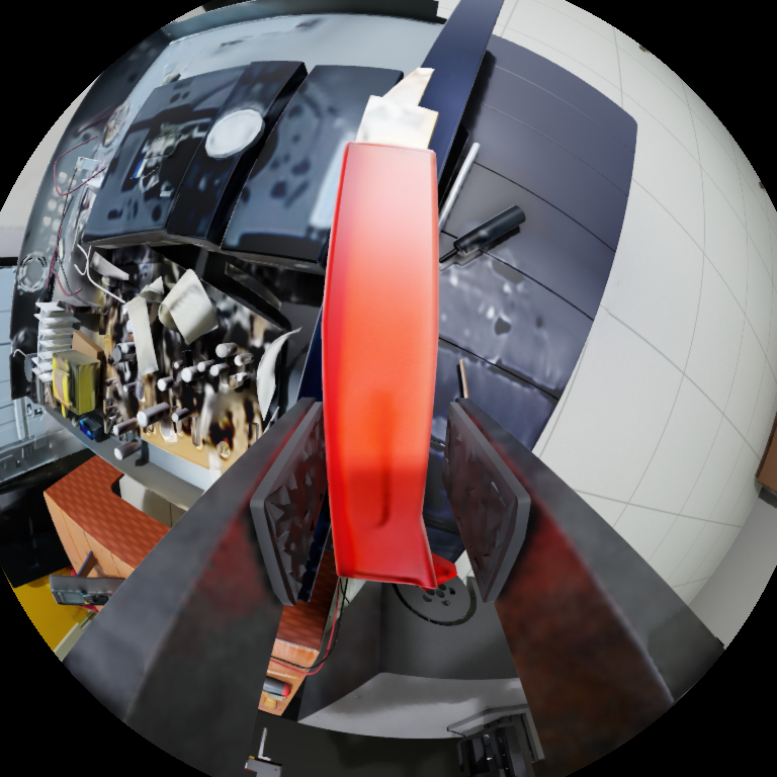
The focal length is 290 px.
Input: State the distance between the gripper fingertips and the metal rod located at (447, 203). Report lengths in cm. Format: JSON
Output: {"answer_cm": 14.0}
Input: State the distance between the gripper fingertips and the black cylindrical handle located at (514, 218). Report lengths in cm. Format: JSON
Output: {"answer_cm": 14.5}
